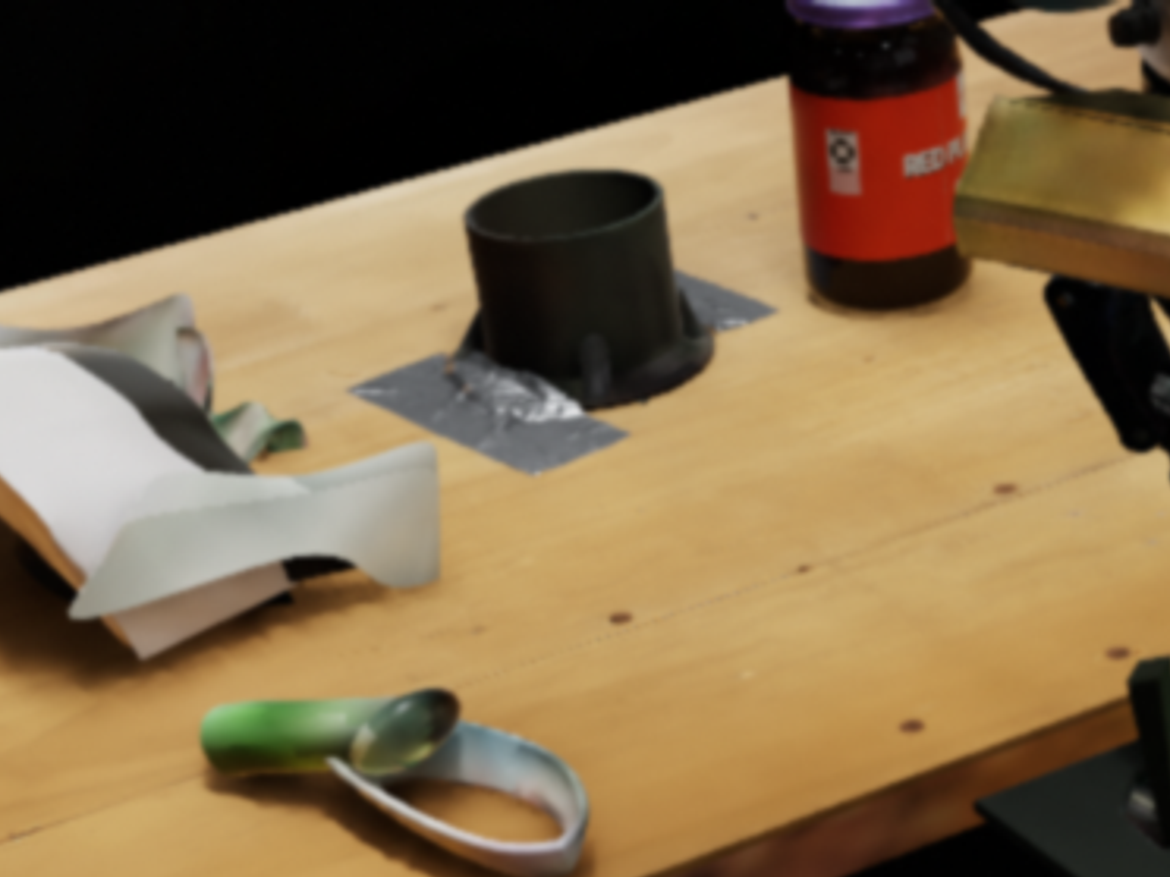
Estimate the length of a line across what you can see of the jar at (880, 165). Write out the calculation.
Real size: about 11.7 cm
Opposite edges: (874, 28), (887, 310)
Size in pixels = sqrt((887 - 874)^2 + (310 - 28)^2) = 282 px
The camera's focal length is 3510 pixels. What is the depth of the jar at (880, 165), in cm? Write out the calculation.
Distance from the camera = focal length * real size / size in pixels = 3510 * 11.7 / 282 = 145.6 cm
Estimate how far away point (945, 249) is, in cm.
142.0
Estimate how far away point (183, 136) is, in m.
1.773
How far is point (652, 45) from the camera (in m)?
1.956
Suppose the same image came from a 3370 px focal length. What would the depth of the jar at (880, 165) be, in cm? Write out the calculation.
Distance from the camera = focal length * real size / size in pixels = 3370 * 11.7 / 282 = 139.8 cm
